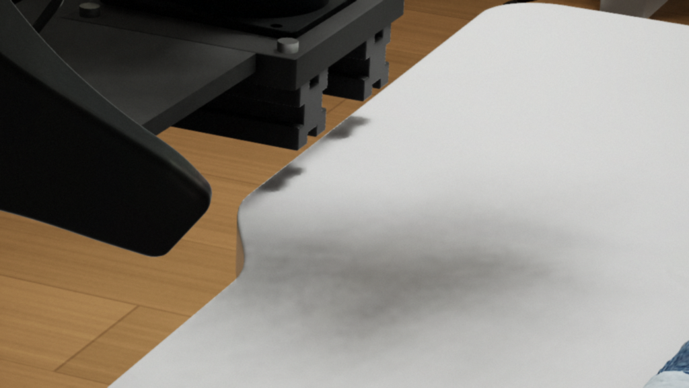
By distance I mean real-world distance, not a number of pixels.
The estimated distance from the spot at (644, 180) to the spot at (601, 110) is 0.090 m.
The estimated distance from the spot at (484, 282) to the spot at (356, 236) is 0.066 m.
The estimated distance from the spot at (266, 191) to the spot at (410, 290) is 0.115 m.
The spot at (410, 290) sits 1.025 m from the camera.
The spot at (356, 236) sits 1.075 m from the camera.
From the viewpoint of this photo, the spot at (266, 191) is 1.116 m away.
